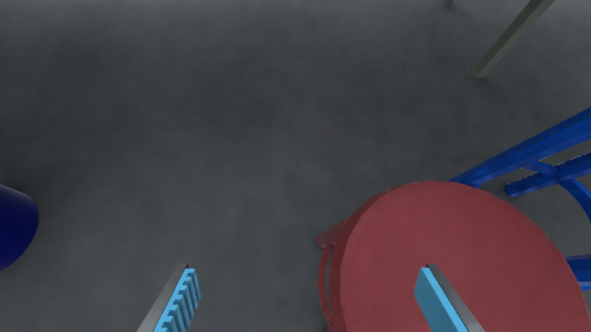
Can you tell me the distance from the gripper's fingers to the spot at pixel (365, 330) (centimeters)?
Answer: 22.8 centimetres
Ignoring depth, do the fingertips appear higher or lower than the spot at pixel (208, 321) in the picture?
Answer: Higher
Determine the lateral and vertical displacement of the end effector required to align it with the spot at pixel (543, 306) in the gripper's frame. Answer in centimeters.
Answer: Right: 27.0 centimetres; down: 17.0 centimetres
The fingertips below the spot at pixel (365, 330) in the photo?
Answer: No
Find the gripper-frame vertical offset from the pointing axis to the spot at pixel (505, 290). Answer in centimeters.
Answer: Down: 16.0 centimetres
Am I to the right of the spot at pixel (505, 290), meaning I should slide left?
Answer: No
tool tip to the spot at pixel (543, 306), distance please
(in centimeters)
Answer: 34.0 centimetres
